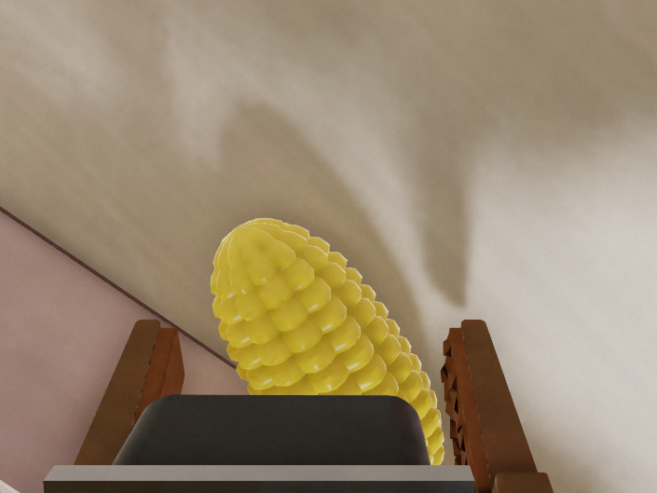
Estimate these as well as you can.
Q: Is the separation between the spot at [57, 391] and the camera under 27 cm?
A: Yes.
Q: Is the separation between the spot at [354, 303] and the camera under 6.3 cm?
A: No.
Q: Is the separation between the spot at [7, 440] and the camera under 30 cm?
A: Yes.
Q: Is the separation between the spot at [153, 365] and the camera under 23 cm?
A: Yes.
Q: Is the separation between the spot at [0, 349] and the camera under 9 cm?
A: No.
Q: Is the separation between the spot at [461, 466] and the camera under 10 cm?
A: Yes.
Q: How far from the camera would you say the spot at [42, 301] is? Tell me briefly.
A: Looks like 15.8 cm.
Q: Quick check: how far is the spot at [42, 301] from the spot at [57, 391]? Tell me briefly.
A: Roughly 2.1 cm.
